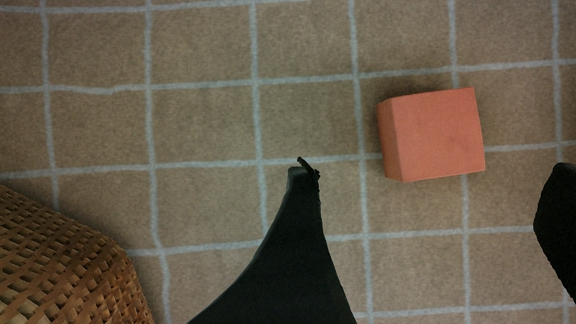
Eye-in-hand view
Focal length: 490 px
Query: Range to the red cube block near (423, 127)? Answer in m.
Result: 0.20 metres
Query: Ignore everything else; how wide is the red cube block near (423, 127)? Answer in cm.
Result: 4 centimetres
